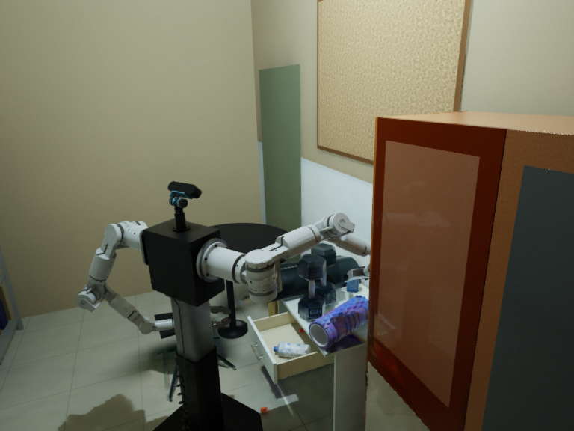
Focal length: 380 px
The purple foam roller @ (350, 319) appears at a camera distance of one hundred eighty-two centimetres.
Of the cabinet @ (439, 195) and the black dumbbell @ (309, 307), the one sitting further away is the black dumbbell.
Taking depth into account, the black dumbbell @ (309, 307) and the cabinet @ (439, 195) are one hundred eight centimetres apart.
Relative to the camera, the spot at pixel (530, 232) sits at a depth of eighty-two centimetres.
